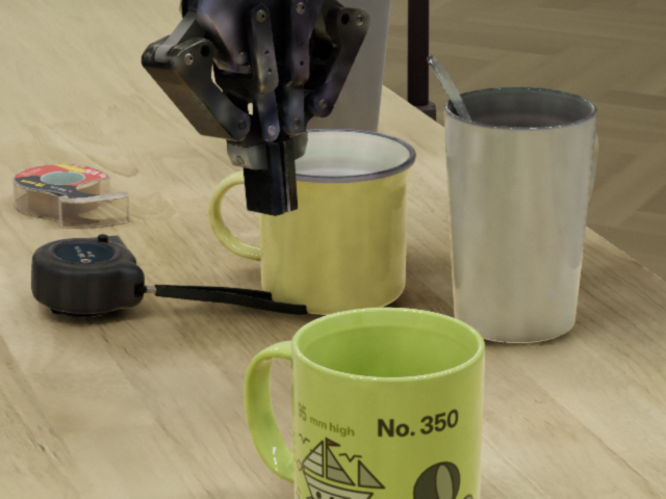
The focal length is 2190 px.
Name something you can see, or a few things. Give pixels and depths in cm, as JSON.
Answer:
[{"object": "metal utensil", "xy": [447, 84], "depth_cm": 121.0}, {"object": "tall mug", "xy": [537, 254], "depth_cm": 119.2}, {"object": "tape measure", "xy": [60, 283], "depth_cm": 123.2}, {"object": "tape dispenser", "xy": [62, 204], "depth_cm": 139.6}, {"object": "green mug", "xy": [405, 440], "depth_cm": 93.7}]

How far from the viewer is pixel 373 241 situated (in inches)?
48.92

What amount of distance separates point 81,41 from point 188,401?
0.776 metres

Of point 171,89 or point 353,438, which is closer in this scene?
point 353,438

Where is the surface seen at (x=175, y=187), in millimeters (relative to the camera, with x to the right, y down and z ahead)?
(-107, -42, 1481)

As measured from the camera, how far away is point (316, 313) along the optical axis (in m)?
1.255

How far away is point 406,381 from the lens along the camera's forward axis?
927 millimetres

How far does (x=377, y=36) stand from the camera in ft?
4.811

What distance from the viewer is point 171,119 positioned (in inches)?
64.44

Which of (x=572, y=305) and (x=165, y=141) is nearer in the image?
(x=572, y=305)

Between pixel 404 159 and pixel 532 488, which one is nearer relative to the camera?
pixel 532 488

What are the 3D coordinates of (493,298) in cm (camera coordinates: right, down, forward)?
(8.9, 2.7, 120.5)

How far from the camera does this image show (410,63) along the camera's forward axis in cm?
191.4

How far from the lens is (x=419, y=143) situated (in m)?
1.576

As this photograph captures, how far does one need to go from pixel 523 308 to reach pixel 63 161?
1.489 feet

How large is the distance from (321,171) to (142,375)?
201 millimetres

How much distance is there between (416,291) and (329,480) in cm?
35.3

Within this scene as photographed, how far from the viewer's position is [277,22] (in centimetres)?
105.5
